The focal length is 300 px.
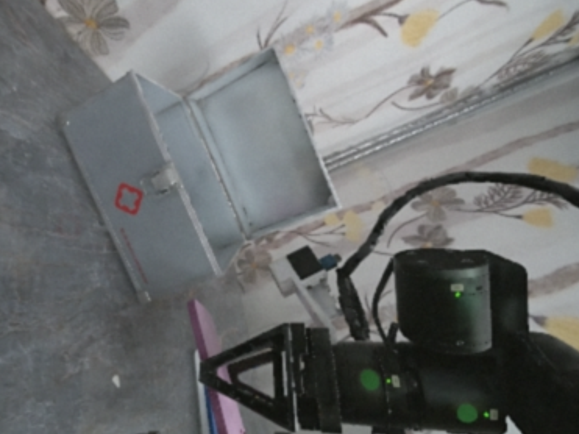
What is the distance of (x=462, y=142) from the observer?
87.6cm

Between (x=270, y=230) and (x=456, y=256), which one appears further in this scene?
(x=270, y=230)

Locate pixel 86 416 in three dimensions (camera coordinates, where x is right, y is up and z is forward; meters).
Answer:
(-0.178, -0.172, 0.220)

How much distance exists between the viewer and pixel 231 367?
29.3cm

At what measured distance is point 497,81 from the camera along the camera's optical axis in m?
0.89

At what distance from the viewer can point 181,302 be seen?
0.44m

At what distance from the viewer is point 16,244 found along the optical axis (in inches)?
8.06

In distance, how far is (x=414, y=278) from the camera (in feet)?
0.76

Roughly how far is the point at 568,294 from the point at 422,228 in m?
0.26

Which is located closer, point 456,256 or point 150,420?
point 456,256

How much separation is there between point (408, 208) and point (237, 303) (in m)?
0.48

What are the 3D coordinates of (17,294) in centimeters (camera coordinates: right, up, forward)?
(-22.2, -6.3, 19.4)

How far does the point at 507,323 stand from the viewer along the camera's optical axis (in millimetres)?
232

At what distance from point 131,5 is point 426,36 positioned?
0.60m

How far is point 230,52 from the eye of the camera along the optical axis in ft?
1.86

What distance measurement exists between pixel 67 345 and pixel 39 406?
0.05m

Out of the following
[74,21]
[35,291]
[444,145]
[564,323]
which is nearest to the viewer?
[35,291]
